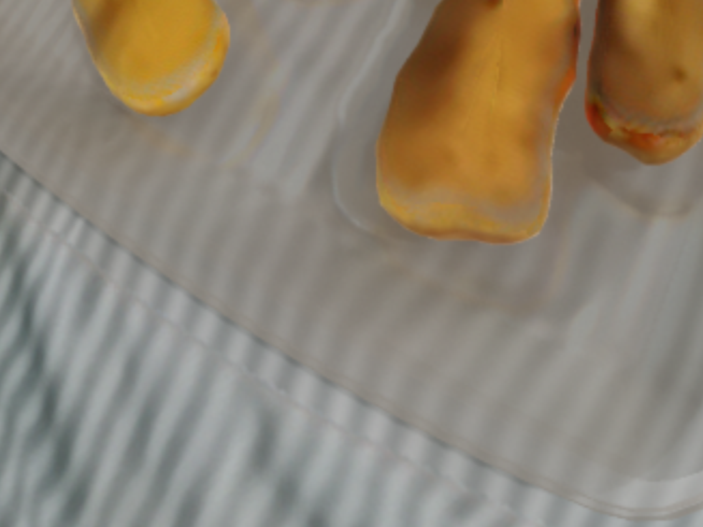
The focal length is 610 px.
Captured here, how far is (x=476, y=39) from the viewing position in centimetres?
14.9

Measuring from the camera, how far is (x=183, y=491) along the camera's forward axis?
0.532 feet

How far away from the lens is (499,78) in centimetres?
14.6

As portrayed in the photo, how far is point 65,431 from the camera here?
0.560 ft

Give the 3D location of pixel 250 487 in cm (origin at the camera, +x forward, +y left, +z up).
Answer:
(16.3, 2.8, -6.4)

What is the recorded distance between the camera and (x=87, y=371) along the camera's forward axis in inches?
6.90

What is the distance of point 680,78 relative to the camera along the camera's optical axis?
141 millimetres

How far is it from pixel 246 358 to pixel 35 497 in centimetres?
8.6

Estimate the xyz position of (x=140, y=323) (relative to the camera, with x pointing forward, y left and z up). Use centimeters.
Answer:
(17.7, 6.3, -2.0)

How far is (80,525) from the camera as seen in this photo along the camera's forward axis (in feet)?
0.55

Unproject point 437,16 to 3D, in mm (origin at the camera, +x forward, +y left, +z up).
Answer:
(156, -24, 68)

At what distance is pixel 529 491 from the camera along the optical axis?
149 millimetres

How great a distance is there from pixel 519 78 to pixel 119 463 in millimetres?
158

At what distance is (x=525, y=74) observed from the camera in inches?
5.74

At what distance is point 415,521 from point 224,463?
55 millimetres
